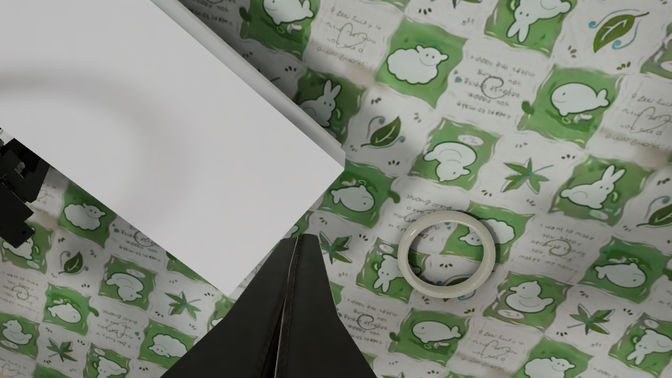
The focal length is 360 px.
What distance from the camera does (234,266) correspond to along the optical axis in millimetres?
194

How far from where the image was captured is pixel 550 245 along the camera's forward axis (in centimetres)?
26.7

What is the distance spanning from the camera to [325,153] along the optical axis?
7.03 inches

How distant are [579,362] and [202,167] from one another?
12.62 inches

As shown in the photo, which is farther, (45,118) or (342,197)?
(342,197)

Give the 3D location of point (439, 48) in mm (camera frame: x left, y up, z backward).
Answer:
(-67, 91, -238)

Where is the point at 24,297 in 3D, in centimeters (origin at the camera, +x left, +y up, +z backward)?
(28.6, -10.0, -32.8)

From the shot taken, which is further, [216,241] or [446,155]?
[446,155]

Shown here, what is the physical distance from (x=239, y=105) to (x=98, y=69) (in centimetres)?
6.7

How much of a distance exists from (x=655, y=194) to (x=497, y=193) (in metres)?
0.10

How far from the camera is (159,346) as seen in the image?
329 millimetres

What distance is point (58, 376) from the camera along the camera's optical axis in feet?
1.15

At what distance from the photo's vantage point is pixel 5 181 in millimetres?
222

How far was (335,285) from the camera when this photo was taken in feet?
0.96

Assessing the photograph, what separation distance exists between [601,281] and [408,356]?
158 mm

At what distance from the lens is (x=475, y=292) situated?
28.4cm
